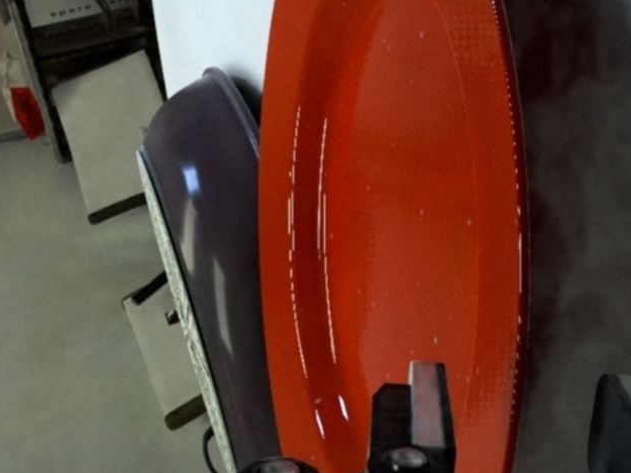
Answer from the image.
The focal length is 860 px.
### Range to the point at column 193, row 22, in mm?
603

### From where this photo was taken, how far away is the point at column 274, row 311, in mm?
391

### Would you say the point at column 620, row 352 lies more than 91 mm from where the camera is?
Yep.

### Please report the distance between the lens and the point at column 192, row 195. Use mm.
446

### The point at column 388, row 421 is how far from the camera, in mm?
147

